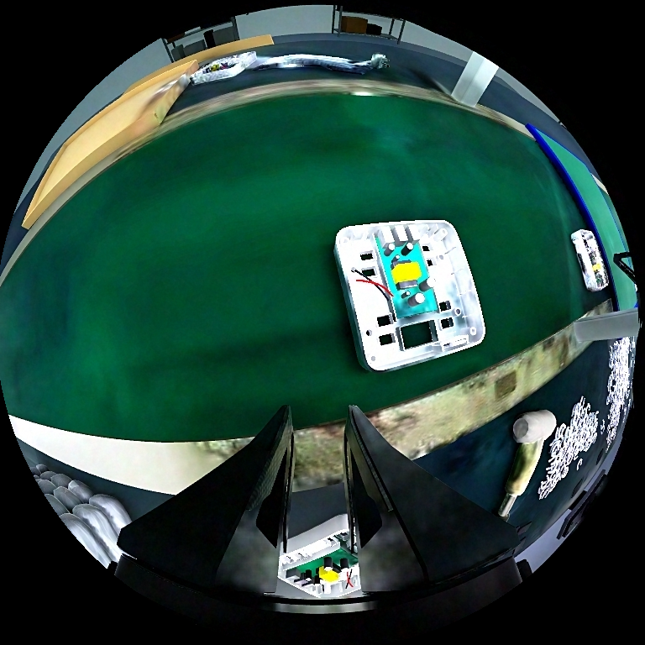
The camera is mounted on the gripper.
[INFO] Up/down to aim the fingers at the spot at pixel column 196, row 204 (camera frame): up
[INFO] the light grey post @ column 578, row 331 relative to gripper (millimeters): right: 335 / up: 4 / forward: 63
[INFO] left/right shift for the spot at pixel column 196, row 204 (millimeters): left: 112
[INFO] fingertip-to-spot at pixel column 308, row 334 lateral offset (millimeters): left: 6
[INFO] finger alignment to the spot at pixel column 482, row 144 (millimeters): right: 236 / up: 236
